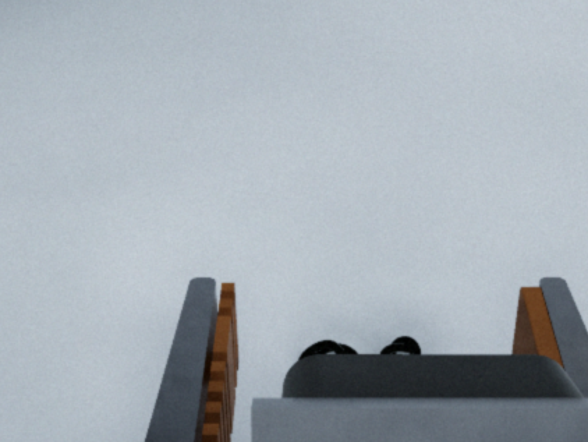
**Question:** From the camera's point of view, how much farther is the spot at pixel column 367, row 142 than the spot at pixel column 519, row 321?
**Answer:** About 5.2 centimeters further away.

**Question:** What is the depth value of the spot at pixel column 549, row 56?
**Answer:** About 21.5 centimeters from the camera.

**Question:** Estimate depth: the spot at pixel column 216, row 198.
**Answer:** Looks like 21.8 centimeters.

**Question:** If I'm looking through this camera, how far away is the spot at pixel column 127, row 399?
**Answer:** Close to 22.0 centimeters.

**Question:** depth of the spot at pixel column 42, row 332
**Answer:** 22.0 centimeters or so.

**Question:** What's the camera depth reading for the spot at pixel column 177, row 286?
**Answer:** It's about 21.9 centimeters away.

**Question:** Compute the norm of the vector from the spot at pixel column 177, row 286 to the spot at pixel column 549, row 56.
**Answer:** Roughly 8.9 centimeters.

